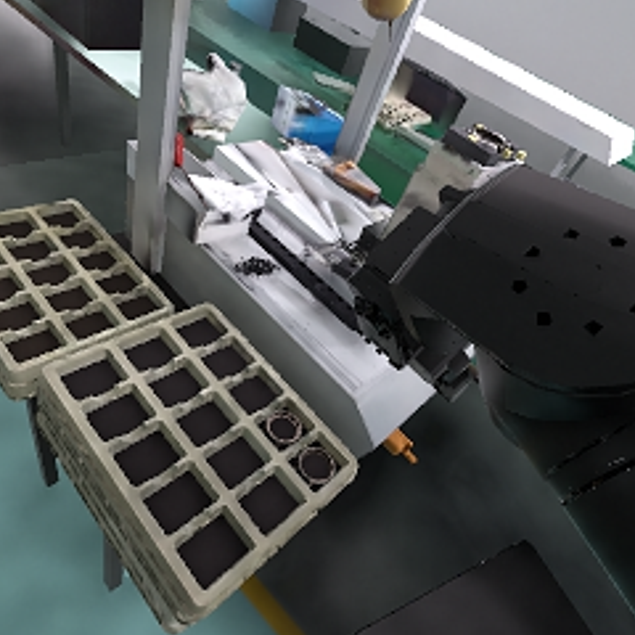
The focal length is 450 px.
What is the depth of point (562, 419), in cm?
17.4
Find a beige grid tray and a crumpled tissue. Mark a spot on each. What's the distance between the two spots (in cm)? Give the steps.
Beige grid tray: at (231, 493), depth: about 45.1 cm
Crumpled tissue: at (212, 107), depth: about 107.4 cm
Difference in the image plane: about 69.7 cm
Depth difference = 107.4 - 45.1 = 62.3 cm
Distance = sqrt(difference in the image plane^2 + depth difference^2) = sqrt(69.7^2 + 62.3^2) = 93.5 cm
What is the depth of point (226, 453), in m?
0.494
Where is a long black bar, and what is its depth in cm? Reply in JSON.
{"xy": [334, 297], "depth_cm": 63.9}
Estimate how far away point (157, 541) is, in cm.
40.2
